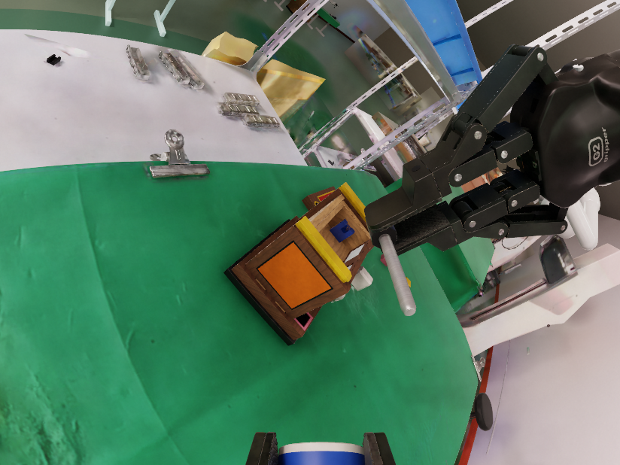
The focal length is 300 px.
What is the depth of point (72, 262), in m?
0.178
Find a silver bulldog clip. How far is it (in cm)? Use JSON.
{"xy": [171, 170], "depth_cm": 28.6}
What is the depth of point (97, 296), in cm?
18.4
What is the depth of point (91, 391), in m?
0.149
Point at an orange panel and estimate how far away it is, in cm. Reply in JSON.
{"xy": [281, 272], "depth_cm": 25.9}
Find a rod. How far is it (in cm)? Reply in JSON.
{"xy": [380, 241], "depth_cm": 14.5}
